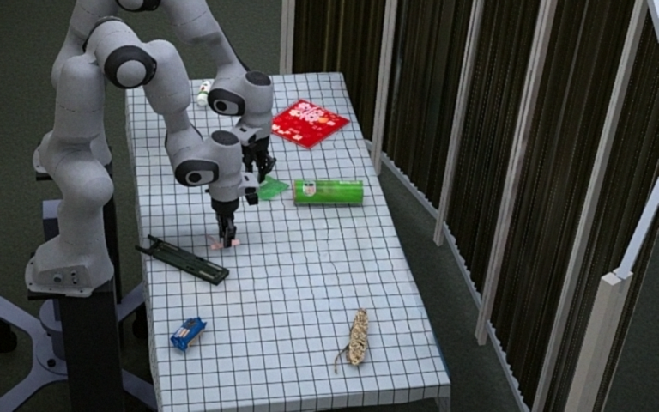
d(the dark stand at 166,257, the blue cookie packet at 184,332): 1.0 ft.
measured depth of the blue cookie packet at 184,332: 9.2 ft.
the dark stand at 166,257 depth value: 10.0 ft.
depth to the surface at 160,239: 10.3 ft.
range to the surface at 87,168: 8.9 ft.
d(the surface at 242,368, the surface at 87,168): 2.0 ft.
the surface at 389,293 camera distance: 9.9 ft.
